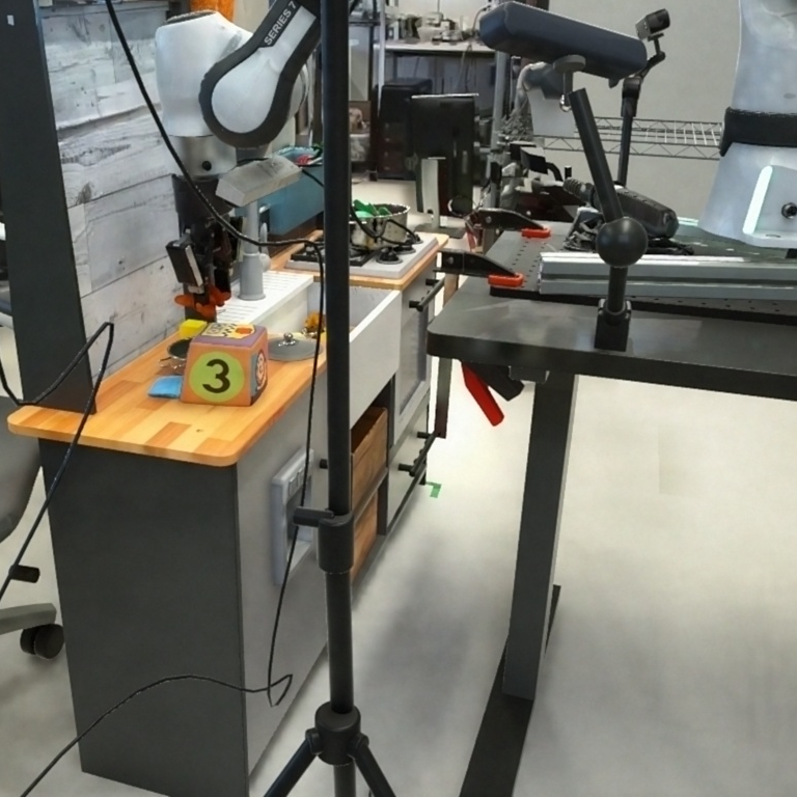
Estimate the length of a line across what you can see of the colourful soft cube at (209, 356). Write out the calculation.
True size ≈ 10.7 cm
Edges: (206, 404), (212, 322)
Size in the image = √((212 - 206)² + (404 - 322)²) = 82 px
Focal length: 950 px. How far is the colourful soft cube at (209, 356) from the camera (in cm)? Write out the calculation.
Distance from the camera = focal length × true size / size in the image = 950 × 10.7 / 82 = 124.0 cm
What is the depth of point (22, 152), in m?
1.037
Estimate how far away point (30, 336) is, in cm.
112.6
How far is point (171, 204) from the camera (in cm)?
136.3
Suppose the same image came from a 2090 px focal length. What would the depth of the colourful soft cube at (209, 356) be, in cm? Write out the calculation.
Distance from the camera = focal length × true size / size in the image = 2090 × 10.7 / 82 = 272.7 cm
